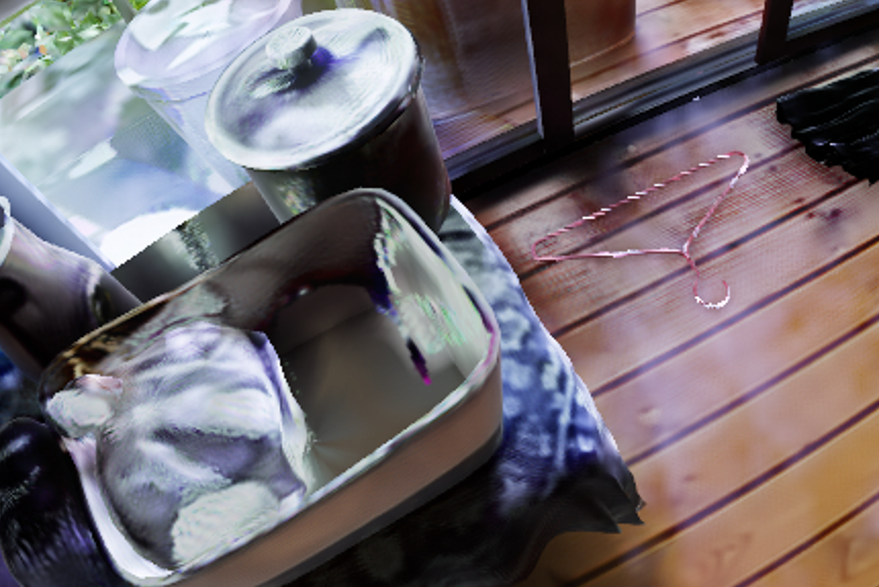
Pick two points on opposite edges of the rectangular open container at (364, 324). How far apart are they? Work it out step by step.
Physical size ≈ 23.7 cm
Edge pixels: (204, 272), (358, 541)
Size in the image = √((358 - 204)² + (541 - 272)²) = 310 px
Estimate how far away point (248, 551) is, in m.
0.419
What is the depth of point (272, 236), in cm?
50.1
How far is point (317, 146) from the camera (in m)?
0.490
